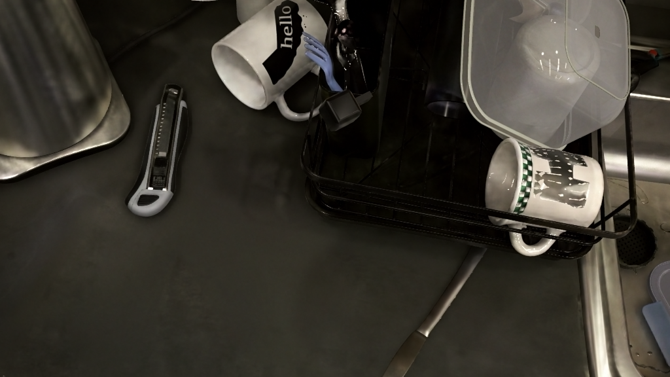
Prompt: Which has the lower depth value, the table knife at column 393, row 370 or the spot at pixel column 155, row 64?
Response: table knife at column 393, row 370

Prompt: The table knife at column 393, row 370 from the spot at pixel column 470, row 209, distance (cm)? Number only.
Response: 17

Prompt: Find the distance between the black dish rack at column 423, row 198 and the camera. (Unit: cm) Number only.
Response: 59

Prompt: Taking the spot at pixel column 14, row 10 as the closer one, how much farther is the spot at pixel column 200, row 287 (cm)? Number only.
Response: 11

